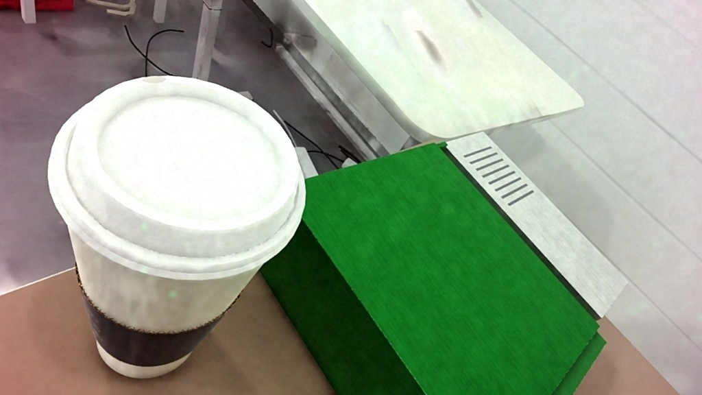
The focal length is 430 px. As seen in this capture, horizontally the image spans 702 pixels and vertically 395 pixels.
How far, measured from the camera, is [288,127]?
1.888m

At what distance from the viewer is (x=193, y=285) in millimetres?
157

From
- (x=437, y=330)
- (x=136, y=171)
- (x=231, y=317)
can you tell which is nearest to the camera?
(x=136, y=171)

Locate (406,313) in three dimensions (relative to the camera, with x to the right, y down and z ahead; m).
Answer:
(0.034, 0.071, 0.267)

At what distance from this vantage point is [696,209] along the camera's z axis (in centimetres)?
127.3

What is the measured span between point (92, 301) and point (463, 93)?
2.107 ft

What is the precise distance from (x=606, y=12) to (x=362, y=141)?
1060 millimetres

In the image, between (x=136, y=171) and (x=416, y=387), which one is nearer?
(x=136, y=171)

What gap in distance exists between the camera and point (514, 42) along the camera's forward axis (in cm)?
101.6

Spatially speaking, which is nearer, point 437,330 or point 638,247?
point 437,330

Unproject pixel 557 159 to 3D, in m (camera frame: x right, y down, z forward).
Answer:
(0.717, -0.132, 1.500)

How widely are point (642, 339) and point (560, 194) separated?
562 mm

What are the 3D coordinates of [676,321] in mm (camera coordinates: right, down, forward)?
(1049, 400, 1392)

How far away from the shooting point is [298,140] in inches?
73.22

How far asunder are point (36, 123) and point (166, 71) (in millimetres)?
550

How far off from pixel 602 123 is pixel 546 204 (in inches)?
44.87

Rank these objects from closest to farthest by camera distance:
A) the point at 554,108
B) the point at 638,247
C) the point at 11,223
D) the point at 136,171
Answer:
the point at 136,171
the point at 554,108
the point at 11,223
the point at 638,247

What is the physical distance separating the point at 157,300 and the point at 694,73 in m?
1.493

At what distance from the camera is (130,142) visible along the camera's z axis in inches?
6.16

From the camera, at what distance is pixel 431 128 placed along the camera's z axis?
1.959 ft

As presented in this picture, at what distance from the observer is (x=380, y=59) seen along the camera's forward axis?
0.663 m

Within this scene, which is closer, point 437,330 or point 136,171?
point 136,171

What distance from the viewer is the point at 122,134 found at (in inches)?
6.19
